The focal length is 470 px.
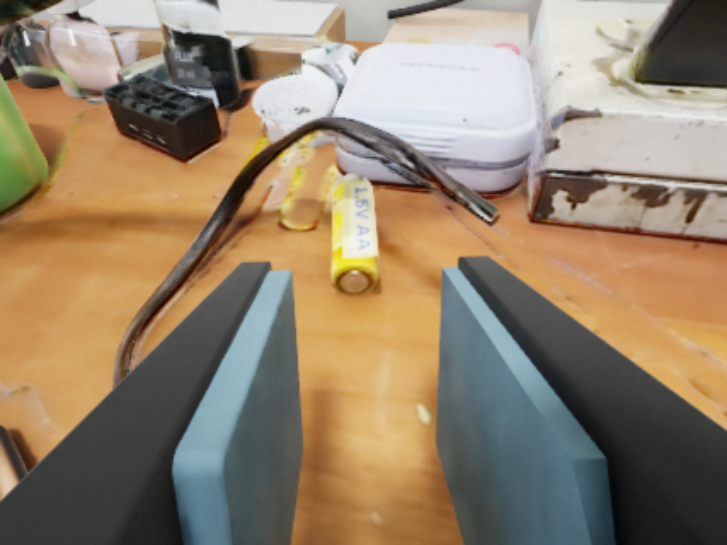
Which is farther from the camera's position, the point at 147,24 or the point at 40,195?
the point at 147,24

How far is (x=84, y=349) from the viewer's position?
0.127 metres

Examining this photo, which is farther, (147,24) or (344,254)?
(147,24)

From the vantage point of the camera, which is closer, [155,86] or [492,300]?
[492,300]

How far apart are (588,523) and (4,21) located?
0.124 meters

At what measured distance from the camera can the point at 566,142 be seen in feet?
0.465

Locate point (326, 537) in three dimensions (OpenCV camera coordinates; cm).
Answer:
(-0.8, 5.4, 9.6)

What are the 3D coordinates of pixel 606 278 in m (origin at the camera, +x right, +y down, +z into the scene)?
(0.074, 0.002, 0.146)

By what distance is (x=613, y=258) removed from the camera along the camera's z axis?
0.500 ft

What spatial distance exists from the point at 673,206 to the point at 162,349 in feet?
0.531

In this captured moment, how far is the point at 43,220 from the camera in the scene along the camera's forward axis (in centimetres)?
16.6

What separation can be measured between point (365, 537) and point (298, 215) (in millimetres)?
106

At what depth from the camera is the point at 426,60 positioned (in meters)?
0.185

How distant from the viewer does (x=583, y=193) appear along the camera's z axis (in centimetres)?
15.4

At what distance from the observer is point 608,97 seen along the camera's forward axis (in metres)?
0.140

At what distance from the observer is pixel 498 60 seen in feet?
0.604

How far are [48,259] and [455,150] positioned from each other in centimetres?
14.0
